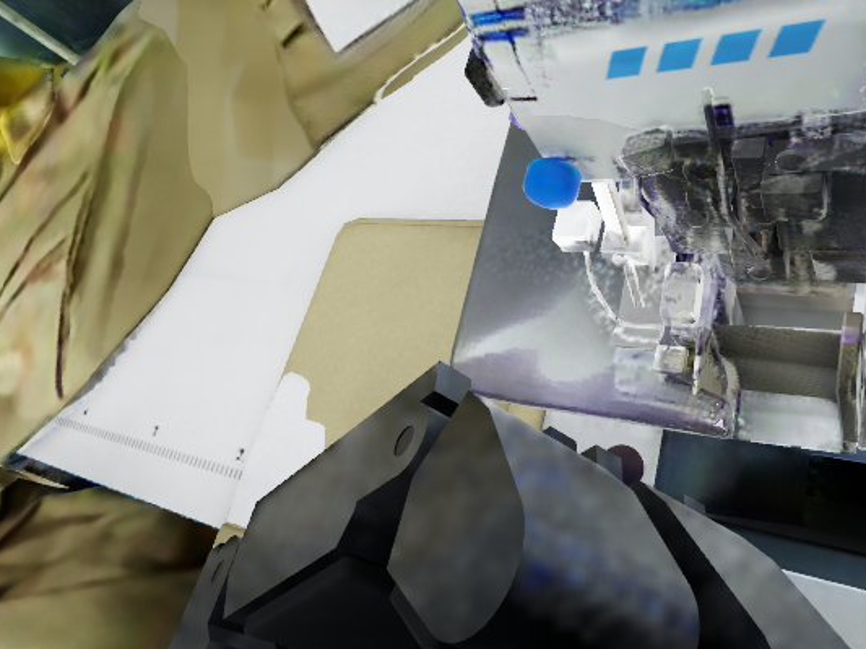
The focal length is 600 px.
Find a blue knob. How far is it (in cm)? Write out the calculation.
Position in the image: (545, 181)
Opposite edges: (525, 177), (578, 190)
Size in pixels = √((578 - 525)² + (190 - 177)²) = 55 px
Actual size ≈ 1.5 cm
Distance = focal length × actual size / size in pixels = 600 × 1.5 / 55 = 16.4 cm
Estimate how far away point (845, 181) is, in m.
0.136
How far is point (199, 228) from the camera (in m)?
0.536
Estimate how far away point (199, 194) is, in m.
0.545
